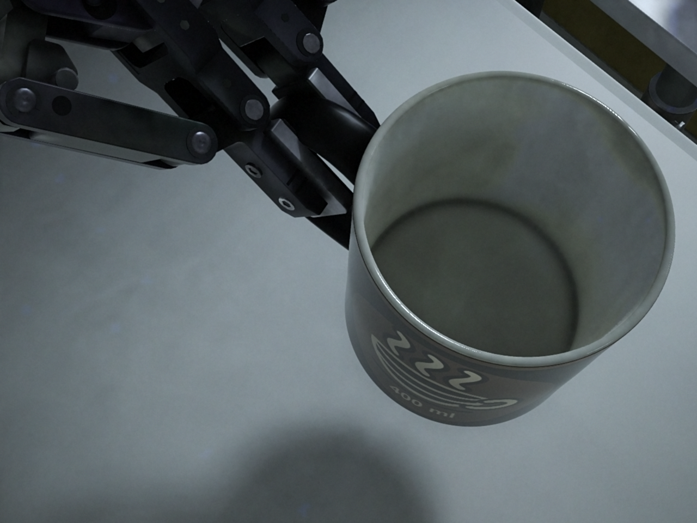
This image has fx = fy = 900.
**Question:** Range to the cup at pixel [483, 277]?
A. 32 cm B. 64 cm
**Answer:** A.

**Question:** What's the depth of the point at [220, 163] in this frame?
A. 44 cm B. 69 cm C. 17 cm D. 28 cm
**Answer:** A.

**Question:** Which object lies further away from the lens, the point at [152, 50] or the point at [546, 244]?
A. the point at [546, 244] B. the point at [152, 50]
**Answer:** A.

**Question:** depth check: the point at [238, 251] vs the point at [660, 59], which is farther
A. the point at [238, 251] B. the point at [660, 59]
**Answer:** B.

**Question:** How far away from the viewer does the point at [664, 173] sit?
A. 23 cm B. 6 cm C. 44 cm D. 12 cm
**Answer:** C.

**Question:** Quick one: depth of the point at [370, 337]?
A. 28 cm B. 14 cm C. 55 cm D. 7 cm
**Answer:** A.

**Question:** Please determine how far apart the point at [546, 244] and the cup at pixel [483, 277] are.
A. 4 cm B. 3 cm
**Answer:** B.

